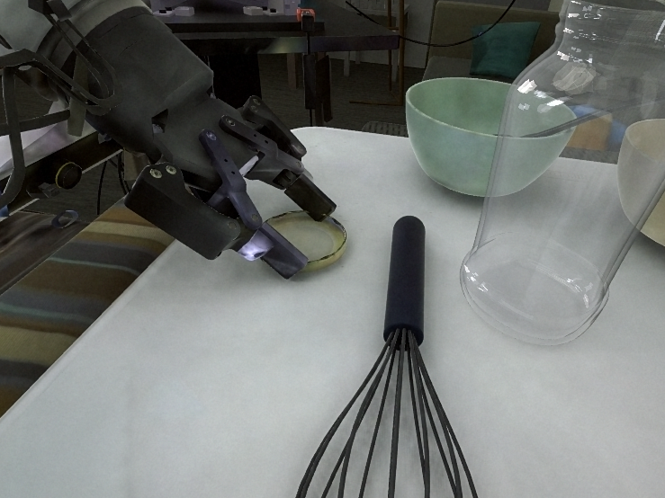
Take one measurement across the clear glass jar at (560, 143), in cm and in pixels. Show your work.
True span ≈ 8.0 cm
Endpoints: (502, 112), (660, 198)
Span in the image = √((660 − 502)² + (198 − 112)²) = 180 px
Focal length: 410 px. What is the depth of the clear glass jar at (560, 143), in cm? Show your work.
Depth = focal length × true span ÷ span in the image = 410 × 8.0 ÷ 180 = 18.2 cm
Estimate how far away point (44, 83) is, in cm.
22.9
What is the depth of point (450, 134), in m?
0.319
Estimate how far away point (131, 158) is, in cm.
60.5
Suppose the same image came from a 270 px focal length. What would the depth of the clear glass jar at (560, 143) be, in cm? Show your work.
Depth = focal length × true span ÷ span in the image = 270 × 8.0 ÷ 180 = 12.0 cm
